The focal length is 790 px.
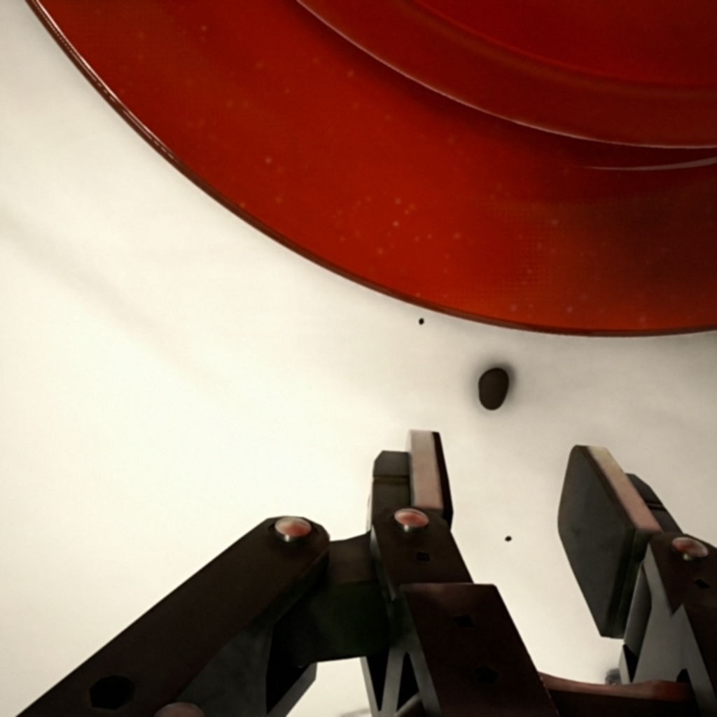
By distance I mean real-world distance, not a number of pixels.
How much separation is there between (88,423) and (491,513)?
0.12 metres

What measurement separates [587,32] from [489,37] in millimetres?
20

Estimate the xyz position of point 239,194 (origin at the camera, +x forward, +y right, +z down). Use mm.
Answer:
(151, -23, -31)

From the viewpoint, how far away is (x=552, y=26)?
0.365 ft

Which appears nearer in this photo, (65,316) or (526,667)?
(526,667)

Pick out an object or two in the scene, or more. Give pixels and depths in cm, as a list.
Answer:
- coffee bean (490,393): 20.5 cm

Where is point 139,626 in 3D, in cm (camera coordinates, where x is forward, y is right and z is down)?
(9.5, -2.6, 3.2)

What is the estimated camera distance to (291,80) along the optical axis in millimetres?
148

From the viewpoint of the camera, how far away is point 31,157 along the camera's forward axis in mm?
183

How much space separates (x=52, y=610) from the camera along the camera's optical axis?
24.8 centimetres

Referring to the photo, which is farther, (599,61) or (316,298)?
(316,298)

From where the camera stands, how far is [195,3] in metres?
0.14

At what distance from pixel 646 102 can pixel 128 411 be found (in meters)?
0.16

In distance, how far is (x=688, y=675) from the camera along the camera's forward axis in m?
0.10

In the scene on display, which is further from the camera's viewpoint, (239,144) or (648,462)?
(648,462)

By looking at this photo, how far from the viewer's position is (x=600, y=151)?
0.16m

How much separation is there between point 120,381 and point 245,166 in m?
0.09

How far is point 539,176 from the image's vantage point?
158mm
